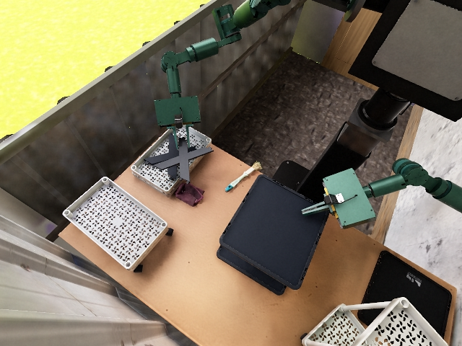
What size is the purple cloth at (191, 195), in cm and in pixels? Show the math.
Physical size ≈ 9.4 cm
Edge pixels: (178, 187), (200, 200)
Size in pixels = sqrt((200 - 178)^2 + (200 - 187)^2) = 26 px
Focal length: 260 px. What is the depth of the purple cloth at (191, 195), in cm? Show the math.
Depth = focal length * physical size / size in pixels = 260 * 9.4 / 26 = 94.0 cm
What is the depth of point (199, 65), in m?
1.411
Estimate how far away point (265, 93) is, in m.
2.502
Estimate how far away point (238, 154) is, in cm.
210.6
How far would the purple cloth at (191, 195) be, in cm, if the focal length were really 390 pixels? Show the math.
Depth = focal length * physical size / size in pixels = 390 * 9.4 / 26 = 141.0 cm
